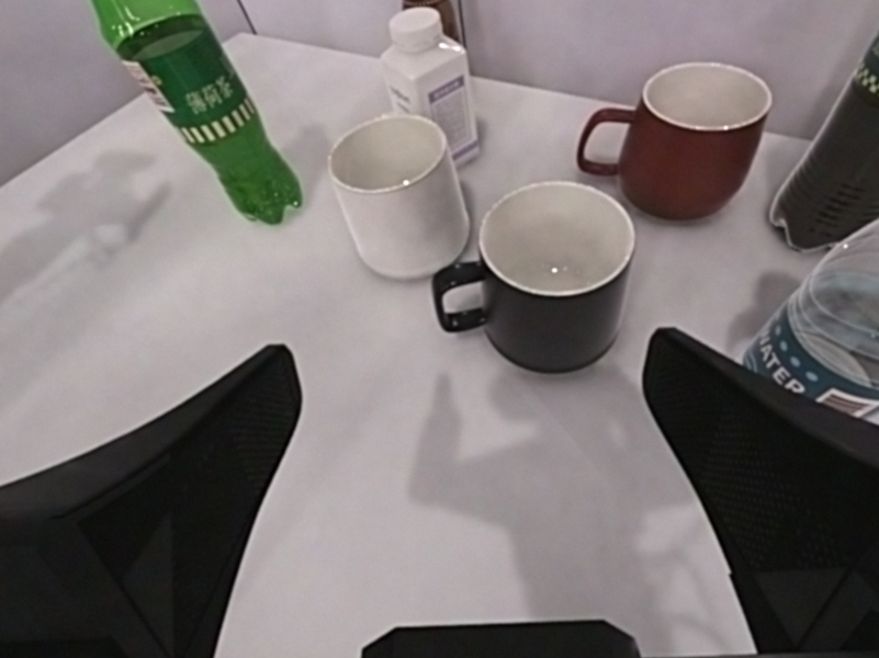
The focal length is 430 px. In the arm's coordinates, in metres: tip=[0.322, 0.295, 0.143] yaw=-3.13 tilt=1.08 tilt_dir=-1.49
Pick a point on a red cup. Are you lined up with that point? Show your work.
Red cup: pixel (701, 104)
Spot straight below the gripper: (501, 477)
Gap right in the picture ≈ 0.178 m
Gap up in the picture ≈ 0.254 m
Picture right, in the arm's axes = (cos(yaw), sin(yaw)) = (cos(-3.13), sin(-3.13)) = (-1.000, -0.012)
Picture up, in the arm's axes = (-sin(yaw), cos(yaw)) = (0.012, -1.000)
Move = gap right * picture right + gap up * picture up = 0.178 * (-1.000, -0.012) + 0.254 * (0.012, -1.000) = (-0.175, -0.256) m
Target = tip + move = (0.322, 0.295) + (-0.175, -0.256) = (0.147, 0.039) m
Distance to move = sqrt((-0.175)^2 + (-0.256)^2) = 0.310 m
Lined up (within 0.02 m)? 0.310 >= 0.02, so no
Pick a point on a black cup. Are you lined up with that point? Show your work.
Black cup: pixel (534, 259)
Spot straight below the gripper: (501, 477)
Gap right in the picture ≈ 0.037 m
Gap up in the picture ≈ 0.147 m
Picture right, in the arm's axes = (cos(yaw), sin(yaw)) = (cos(-3.13), sin(-3.13)) = (-1.000, -0.012)
Picture up, in the arm's axes = (-sin(yaw), cos(yaw)) = (0.012, -1.000)
Move = gap right * picture right + gap up * picture up = 0.037 * (-1.000, -0.012) + 0.147 * (0.012, -1.000) = (-0.035, -0.147) m
Target = tip + move = (0.322, 0.295) + (-0.035, -0.147) = (0.287, 0.148) m
Distance to move = sqrt((-0.035)^2 + (-0.147)^2) = 0.151 m
Lined up (within 0.02 m)? 0.151 >= 0.02, so no
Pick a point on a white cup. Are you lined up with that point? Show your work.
White cup: pixel (371, 185)
Spot straight below the gripper: (501, 477)
Gap right in the picture ≈ -0.088 m
Gap up in the picture ≈ 0.224 m
Picture right, in the arm's axes = (cos(yaw), sin(yaw)) = (cos(-3.13), sin(-3.13)) = (-1.000, -0.012)
Picture up, in the arm's axes = (-sin(yaw), cos(yaw)) = (0.012, -1.000)
Move = gap right * picture right + gap up * picture up = -0.088 * (-1.000, -0.012) + 0.224 * (0.012, -1.000) = (0.091, -0.223) m
Target = tip + move = (0.322, 0.295) + (0.091, -0.223) = (0.413, 0.072) m
Distance to move = sqrt(0.091^2 + (-0.223)^2) = 0.241 m
Lined up (within 0.02 m)? 0.241 >= 0.02, so no
